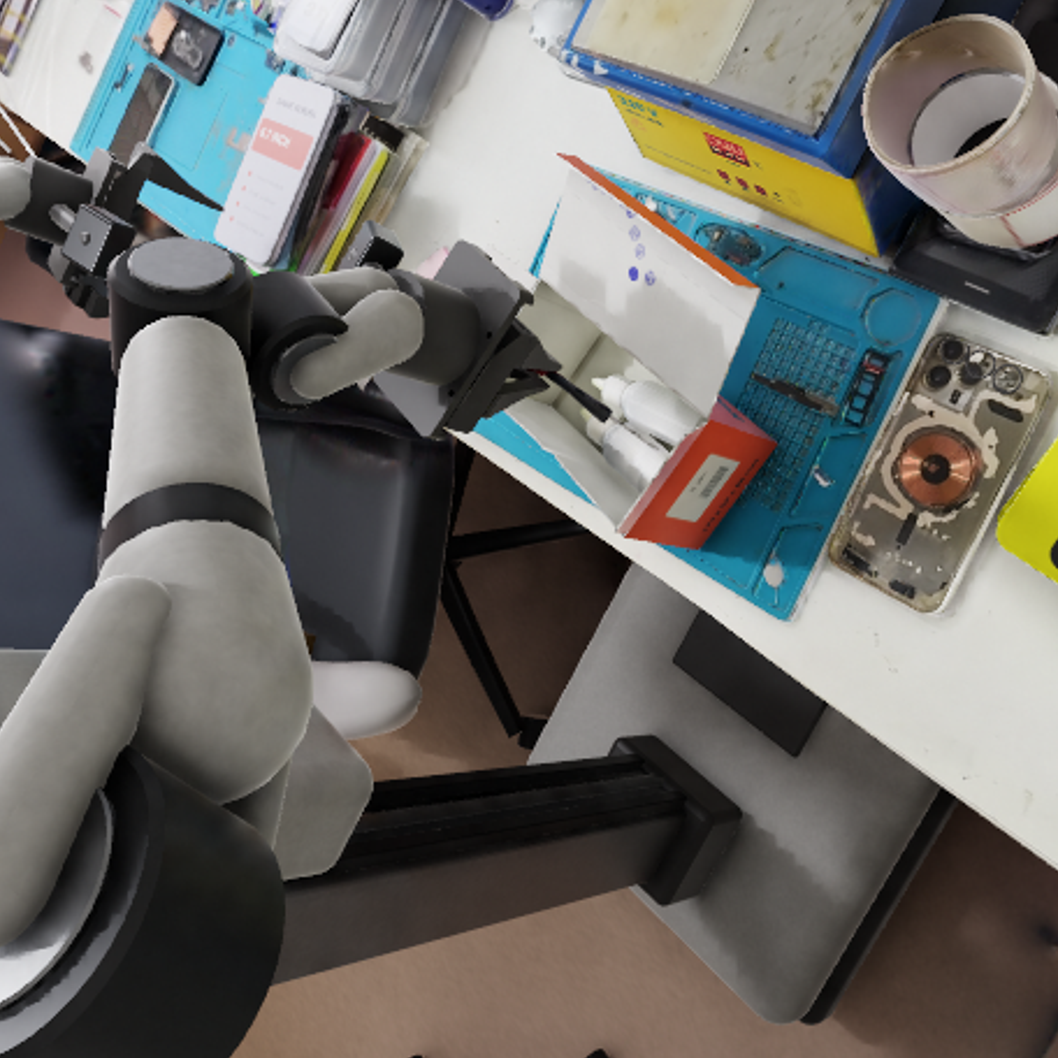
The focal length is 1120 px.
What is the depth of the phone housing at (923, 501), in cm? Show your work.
Physical size ≈ 16.1 cm
Edge pixels: (880, 591), (998, 350)
Apparent size = √((998 - 880)² + (591 - 350)²) = 268 px
Distance = focal length · physical size / apparent size = 1120 · 16.1 / 268 = 67.3 cm
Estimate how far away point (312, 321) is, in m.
0.545
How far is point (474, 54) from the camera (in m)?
1.005
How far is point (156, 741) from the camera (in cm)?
32.8
